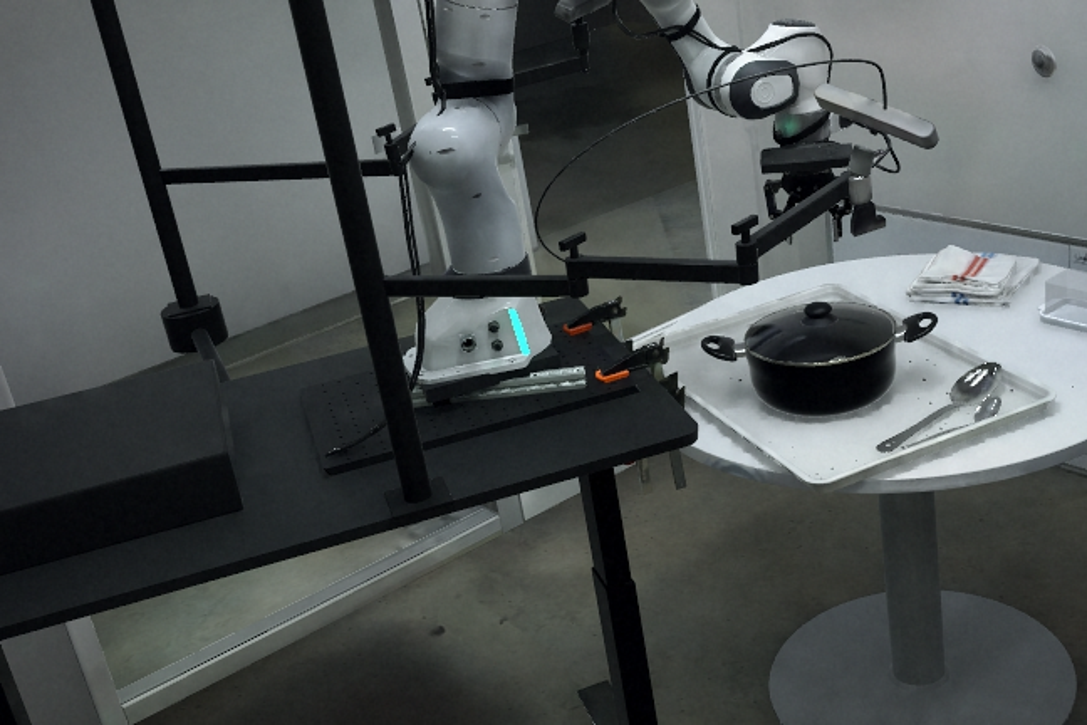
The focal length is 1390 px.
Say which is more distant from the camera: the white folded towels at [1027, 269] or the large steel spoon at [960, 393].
the white folded towels
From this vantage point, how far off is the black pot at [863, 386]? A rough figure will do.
7 feet
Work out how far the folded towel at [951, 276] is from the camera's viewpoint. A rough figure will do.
8 feet
